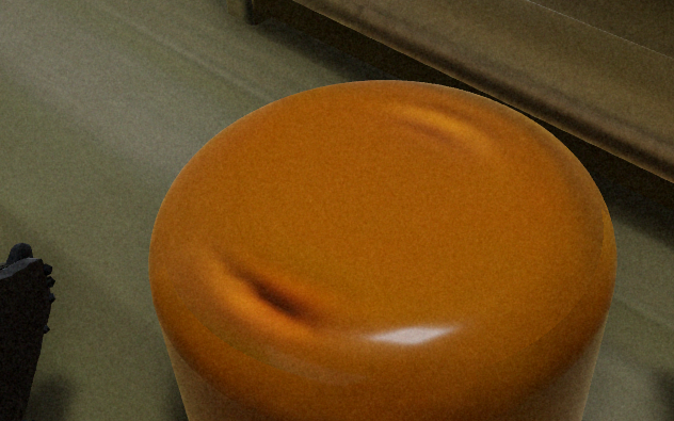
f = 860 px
(1) Tell me the distance from the viewpoint to pixel [661, 35]. A rough figure will do.
Solution: approximately 6 in
(2) How far do you reckon pixel [661, 35] is from pixel [517, 228]? A rough figure will do.
Solution: approximately 3 in
(3) From pixel [30, 370], how far is pixel [364, 138]? A rough figure will do.
Solution: approximately 2 in
